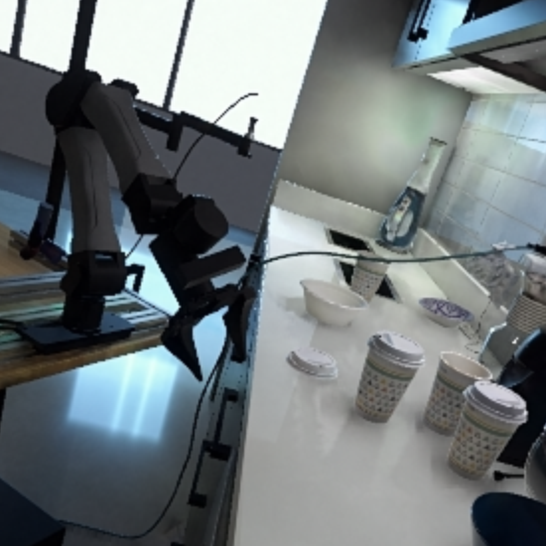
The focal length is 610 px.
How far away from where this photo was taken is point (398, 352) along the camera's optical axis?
2.772 feet

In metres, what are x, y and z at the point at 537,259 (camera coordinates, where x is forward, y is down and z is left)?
(1.326, -0.031, -0.600)

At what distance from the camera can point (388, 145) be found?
7.743ft

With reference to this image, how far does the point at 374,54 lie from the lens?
2.28 metres

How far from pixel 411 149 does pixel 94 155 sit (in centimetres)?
158.4

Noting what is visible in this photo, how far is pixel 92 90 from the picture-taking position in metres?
0.99

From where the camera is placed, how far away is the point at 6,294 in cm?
120.6

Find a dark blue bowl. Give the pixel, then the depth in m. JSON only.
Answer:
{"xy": [535, 521], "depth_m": 0.653}

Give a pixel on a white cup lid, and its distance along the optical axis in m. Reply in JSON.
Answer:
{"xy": [326, 366], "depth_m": 0.992}

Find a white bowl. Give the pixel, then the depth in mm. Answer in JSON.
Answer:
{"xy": [332, 312], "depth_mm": 1233}

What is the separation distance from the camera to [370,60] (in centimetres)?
228.4

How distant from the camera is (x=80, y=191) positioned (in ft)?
3.38

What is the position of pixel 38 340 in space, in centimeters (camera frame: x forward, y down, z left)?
(99.0, 11.1, 36.0)

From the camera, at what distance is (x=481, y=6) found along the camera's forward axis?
1.42m

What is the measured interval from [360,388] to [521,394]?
0.791 feet
